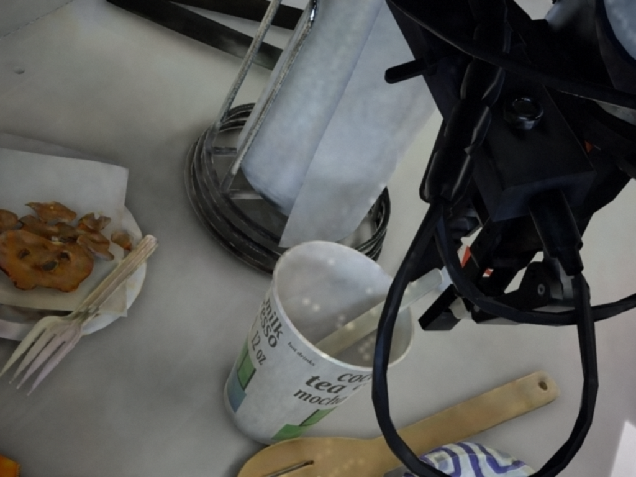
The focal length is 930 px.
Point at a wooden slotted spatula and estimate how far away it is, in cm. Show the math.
Position in the image: (449, 422)
Opposite edges: (472, 397), (486, 430)
Size in the image = √((486 - 472)² + (430 - 397)²) = 36 px
Real size ≈ 2.5 cm
Depth = focal length × real size / size in the image = 930 × 2.5 / 36 = 64.6 cm
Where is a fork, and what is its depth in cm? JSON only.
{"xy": [56, 327], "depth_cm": 52.8}
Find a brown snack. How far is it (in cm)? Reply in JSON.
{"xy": [68, 279], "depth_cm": 57.3}
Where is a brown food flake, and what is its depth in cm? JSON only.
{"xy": [63, 214], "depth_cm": 60.3}
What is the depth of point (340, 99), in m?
0.591
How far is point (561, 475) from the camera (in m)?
0.668
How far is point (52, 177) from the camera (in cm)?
60.4
